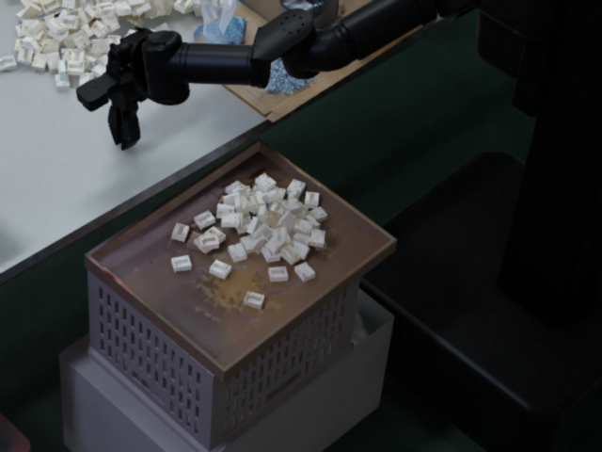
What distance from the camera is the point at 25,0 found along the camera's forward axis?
3635 mm

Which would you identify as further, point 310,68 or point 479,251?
point 479,251

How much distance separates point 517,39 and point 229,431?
3.167 feet

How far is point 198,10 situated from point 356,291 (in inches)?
28.83

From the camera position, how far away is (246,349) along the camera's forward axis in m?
3.226

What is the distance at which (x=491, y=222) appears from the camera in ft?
12.844

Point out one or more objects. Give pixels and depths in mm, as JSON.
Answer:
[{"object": "perforated plastic basket", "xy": [103, 309], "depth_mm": 3391}]

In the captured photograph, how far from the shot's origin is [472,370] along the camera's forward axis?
142.86 inches

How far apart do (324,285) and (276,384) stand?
23.5 centimetres

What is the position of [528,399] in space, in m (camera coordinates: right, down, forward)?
(0.481, 0.368, 3.574)

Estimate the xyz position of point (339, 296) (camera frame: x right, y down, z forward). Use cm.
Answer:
(7.7, 14.1, 339.9)

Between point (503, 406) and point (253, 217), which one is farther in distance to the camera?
point (503, 406)

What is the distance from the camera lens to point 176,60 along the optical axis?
311.3 centimetres

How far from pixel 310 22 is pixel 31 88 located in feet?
2.425

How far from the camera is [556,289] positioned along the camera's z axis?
3631 millimetres

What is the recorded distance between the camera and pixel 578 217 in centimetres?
346.0

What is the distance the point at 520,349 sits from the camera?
12.022ft

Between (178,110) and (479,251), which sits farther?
(479,251)
